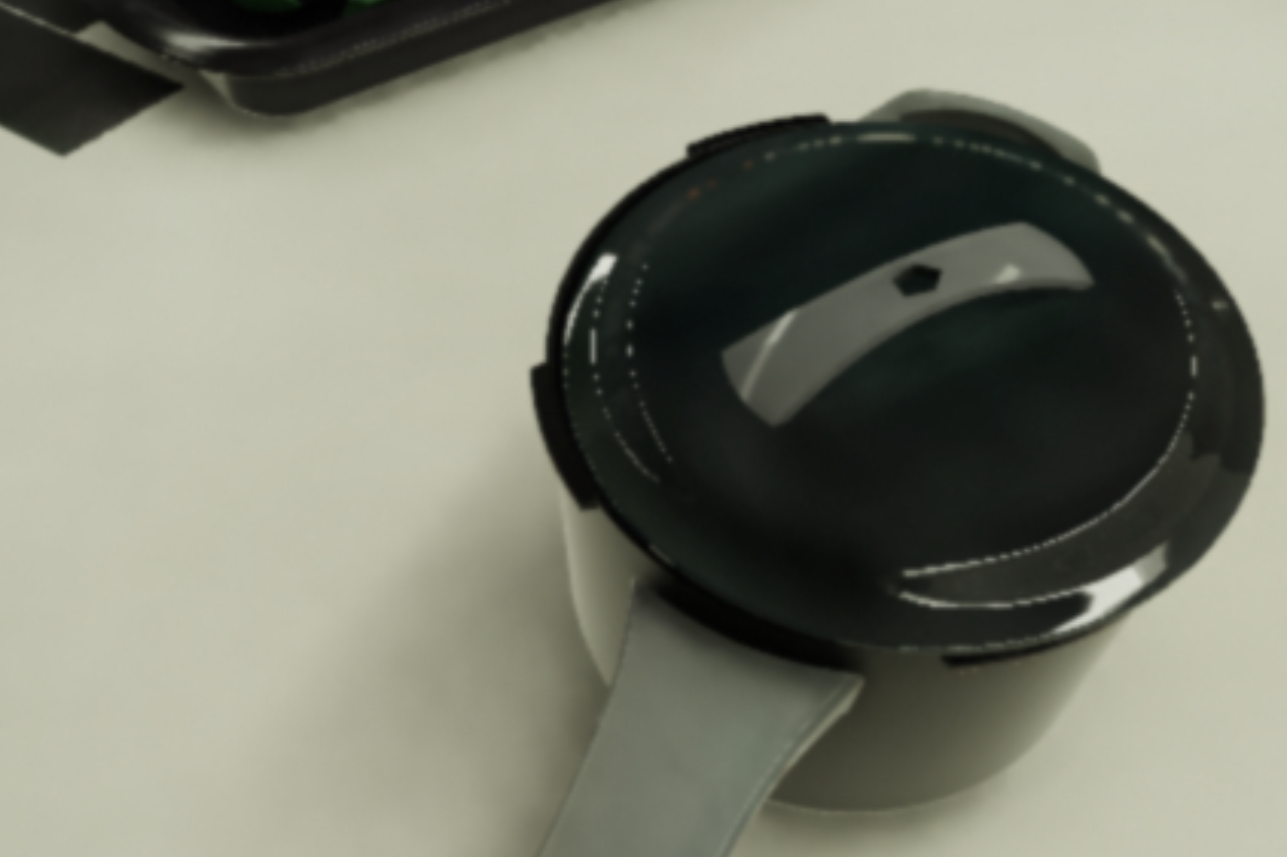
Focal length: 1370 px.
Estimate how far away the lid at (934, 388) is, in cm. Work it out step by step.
True span ≈ 11.1 cm
Opposite edges: (564, 388), (1262, 388)
Span in the image = 1262 − 564 = 698 px
Distance from the camera = focal length × true span / span in the image = 1370 × 11.1 / 698 = 21.8 cm
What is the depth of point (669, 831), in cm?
18.8
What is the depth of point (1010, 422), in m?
0.208
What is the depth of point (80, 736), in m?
0.278
